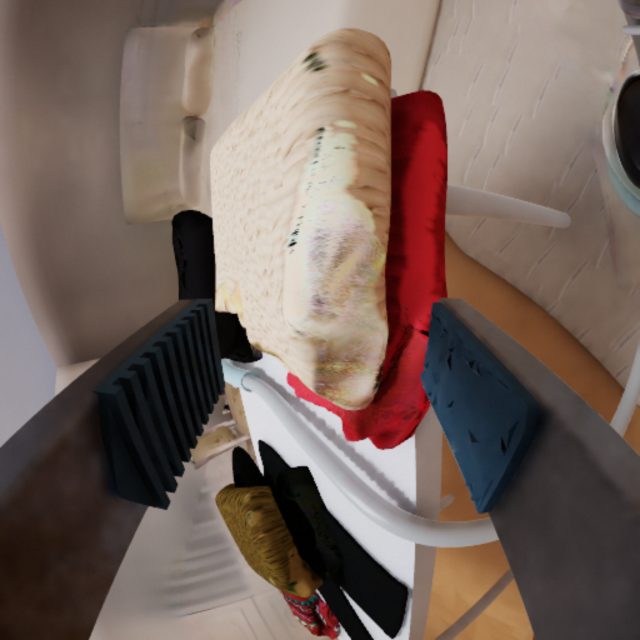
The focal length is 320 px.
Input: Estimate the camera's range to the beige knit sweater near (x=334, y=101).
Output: I'd say 11.2 centimeters.
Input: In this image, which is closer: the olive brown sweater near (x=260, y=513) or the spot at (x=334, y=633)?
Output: The olive brown sweater near (x=260, y=513).
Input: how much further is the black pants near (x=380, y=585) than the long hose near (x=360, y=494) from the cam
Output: It's 4.5 centimeters farther away.
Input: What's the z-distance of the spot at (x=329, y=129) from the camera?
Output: It's roughly 11.6 centimeters from the lens.
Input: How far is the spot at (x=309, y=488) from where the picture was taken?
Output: It's roughly 43.2 centimeters from the lens.
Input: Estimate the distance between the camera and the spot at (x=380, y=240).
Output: It's roughly 13.9 centimeters from the lens.
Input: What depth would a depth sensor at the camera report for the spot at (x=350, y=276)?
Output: Looks like 14.4 centimeters.
